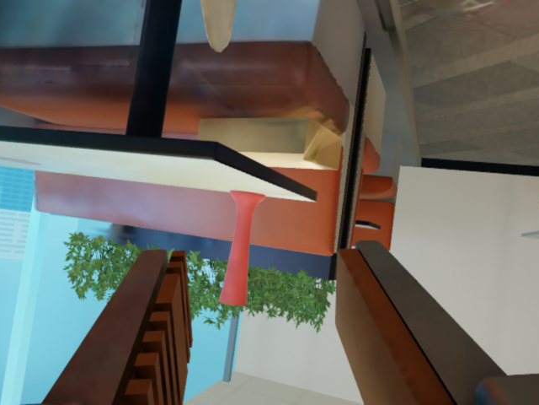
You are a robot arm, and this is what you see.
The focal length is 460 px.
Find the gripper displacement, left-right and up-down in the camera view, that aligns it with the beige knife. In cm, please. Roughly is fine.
left 1, up 5

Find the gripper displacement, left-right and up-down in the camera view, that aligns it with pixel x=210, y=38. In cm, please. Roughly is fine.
left 1, up 4

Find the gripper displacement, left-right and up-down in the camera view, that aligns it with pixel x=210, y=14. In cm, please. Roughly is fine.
left 1, up 5

